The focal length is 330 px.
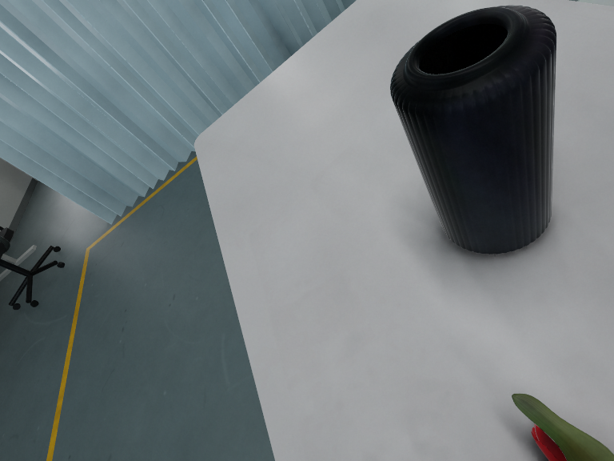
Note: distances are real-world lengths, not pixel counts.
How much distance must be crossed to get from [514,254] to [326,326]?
0.199 metres

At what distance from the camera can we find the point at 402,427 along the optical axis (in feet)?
0.977

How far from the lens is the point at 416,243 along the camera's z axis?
0.384m

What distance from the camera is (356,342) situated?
356 millimetres

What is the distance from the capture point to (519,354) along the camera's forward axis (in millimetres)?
289

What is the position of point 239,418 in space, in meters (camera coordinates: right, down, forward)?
(-0.254, 0.689, 1.192)

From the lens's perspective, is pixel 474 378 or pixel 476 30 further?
pixel 474 378

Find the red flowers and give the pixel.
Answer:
(568, 446)

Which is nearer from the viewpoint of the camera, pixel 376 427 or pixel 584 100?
pixel 376 427

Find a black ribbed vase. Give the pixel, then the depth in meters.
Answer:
[499, 57], 0.198 meters

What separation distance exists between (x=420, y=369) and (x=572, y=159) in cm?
25.4

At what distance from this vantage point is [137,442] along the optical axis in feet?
4.421

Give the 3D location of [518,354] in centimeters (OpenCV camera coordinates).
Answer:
(17.0, 10.1, 29.0)

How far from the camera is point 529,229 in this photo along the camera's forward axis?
0.308 m

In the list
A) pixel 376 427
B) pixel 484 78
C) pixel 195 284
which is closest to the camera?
pixel 484 78

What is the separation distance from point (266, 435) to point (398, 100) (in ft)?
3.929

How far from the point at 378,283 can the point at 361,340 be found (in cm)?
6.5

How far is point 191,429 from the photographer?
1.260 metres

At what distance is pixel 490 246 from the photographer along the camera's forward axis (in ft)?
1.067
